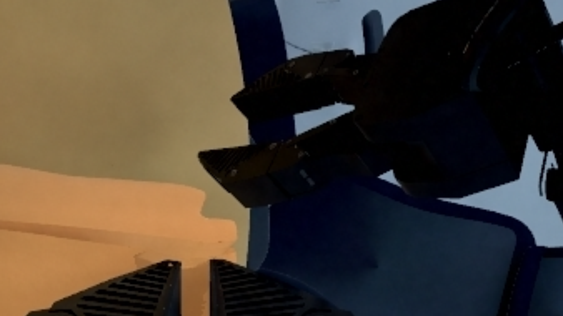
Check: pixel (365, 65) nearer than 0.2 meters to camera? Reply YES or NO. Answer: NO
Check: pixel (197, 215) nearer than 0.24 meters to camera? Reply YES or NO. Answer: YES
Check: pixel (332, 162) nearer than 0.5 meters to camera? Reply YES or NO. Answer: YES
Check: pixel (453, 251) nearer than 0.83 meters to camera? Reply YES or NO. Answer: NO
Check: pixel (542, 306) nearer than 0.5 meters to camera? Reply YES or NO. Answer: NO
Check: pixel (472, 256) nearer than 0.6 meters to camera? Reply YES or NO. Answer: NO
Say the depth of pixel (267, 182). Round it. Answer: approx. 0.27 meters
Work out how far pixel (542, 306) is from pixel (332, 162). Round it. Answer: approx. 0.92 meters
